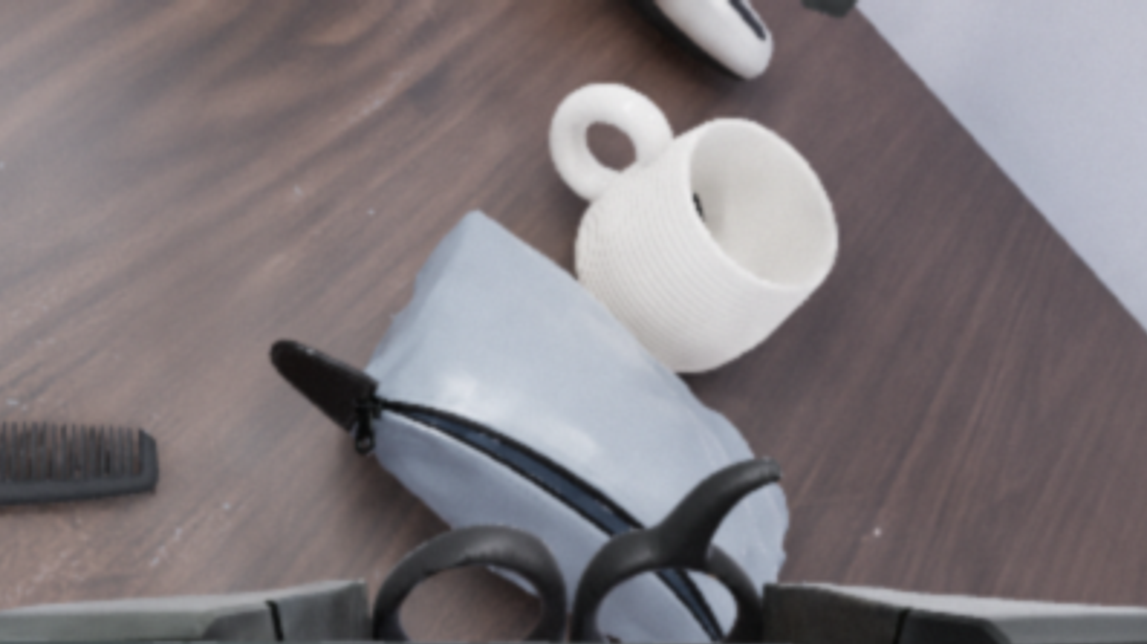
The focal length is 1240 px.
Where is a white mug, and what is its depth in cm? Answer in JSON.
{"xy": [752, 244], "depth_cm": 54.7}
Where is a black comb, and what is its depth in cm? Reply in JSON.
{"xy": [93, 486], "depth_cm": 38.9}
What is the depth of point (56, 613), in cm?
10.1
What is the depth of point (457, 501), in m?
0.39
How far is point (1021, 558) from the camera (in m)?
0.61
